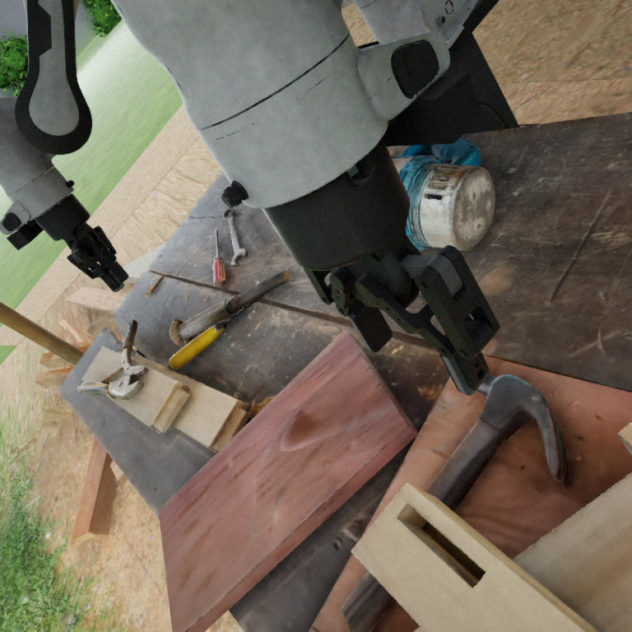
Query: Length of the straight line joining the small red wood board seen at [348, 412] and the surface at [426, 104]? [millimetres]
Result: 377 mm.
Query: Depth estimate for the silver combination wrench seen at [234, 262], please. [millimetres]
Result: 1046 mm.
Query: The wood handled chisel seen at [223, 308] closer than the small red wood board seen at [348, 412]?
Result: No.
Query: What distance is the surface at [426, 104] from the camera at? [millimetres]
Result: 268 mm.
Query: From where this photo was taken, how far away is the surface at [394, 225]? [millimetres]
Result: 275 mm.
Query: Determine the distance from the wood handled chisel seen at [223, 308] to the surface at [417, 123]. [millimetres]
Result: 672 mm.
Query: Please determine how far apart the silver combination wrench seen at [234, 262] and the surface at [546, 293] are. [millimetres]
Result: 645 mm.
